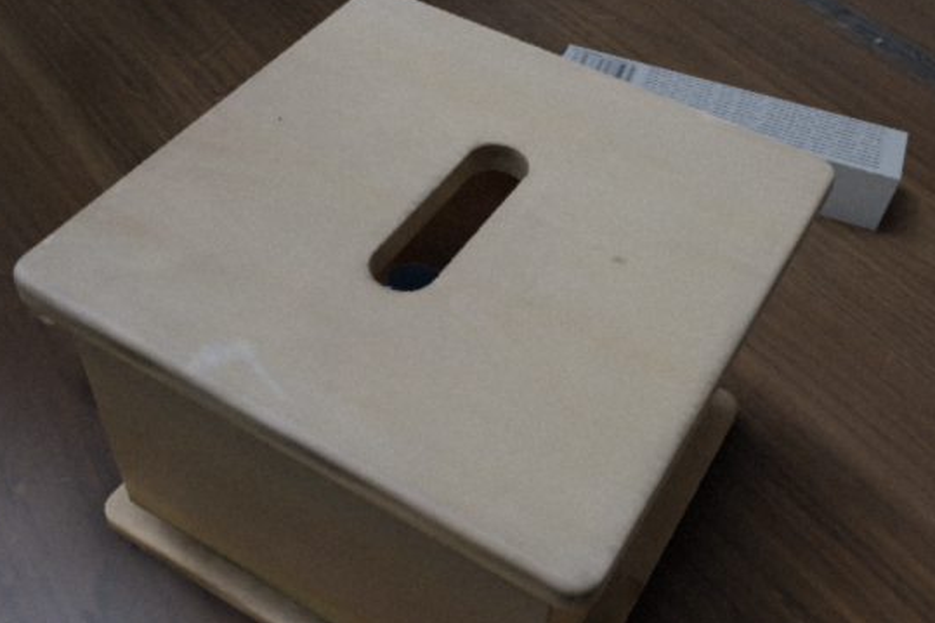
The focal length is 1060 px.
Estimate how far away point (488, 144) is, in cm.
27.8
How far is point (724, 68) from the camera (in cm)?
49.6
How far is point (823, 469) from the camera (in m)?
0.352
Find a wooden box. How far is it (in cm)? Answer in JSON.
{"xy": [448, 462], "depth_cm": 21.3}
